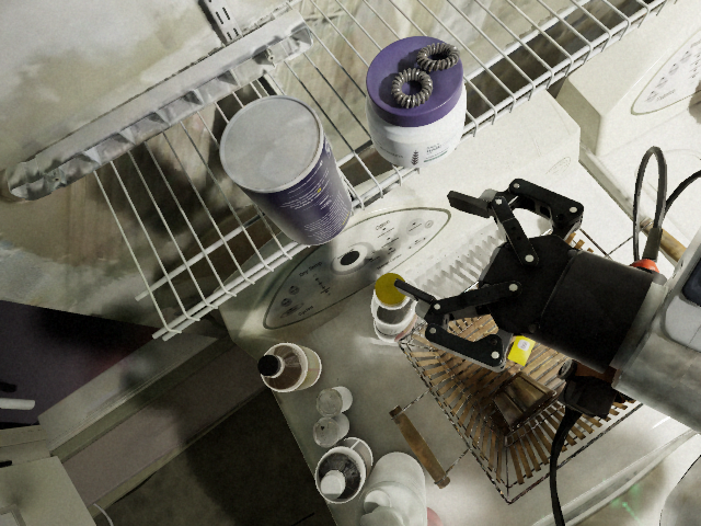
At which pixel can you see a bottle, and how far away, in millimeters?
(297, 367), 578 millimeters

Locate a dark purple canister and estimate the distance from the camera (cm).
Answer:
(295,146), 31.3 cm

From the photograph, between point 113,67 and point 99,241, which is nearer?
point 113,67

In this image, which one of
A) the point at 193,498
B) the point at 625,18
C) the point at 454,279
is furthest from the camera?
the point at 193,498

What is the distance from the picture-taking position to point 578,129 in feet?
2.17

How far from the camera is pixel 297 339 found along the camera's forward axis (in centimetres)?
72.1

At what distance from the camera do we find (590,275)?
0.851 ft

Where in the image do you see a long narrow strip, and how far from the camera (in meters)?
(182,88), 0.481 meters

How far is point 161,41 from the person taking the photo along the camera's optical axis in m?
0.51

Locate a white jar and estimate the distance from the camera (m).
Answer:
[431,151], 0.403 m

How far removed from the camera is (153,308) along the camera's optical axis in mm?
1053

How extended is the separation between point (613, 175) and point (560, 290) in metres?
0.57

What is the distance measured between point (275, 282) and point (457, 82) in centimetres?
38.5

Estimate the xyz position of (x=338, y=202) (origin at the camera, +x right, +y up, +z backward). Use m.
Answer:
(-0.011, 0.058, -0.385)

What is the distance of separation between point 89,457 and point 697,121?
204.6 cm

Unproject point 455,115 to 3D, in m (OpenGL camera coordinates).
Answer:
(0.098, 0.139, -0.379)

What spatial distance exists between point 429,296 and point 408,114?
0.16 m

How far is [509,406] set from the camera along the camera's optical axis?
0.58 metres

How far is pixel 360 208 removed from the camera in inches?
17.99

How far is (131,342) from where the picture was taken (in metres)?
1.57

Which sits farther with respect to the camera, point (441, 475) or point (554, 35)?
point (554, 35)

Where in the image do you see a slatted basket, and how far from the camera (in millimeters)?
(399, 419), 541 millimeters
